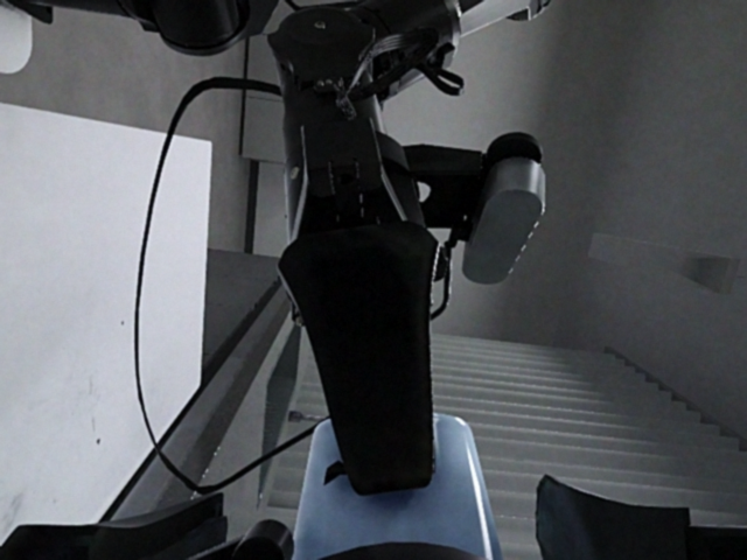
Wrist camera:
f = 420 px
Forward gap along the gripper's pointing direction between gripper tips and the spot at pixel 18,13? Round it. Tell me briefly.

Around 14 cm forward.

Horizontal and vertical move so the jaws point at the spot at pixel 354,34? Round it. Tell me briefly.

Translate 1 cm left and 22 cm up.

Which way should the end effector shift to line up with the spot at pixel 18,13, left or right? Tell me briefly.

The answer is left.

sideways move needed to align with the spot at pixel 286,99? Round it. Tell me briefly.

Should be 5 cm left.

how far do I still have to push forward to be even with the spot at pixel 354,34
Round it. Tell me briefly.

Roughly 6 cm.

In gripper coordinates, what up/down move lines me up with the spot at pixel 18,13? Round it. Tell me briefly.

Shift 31 cm up.

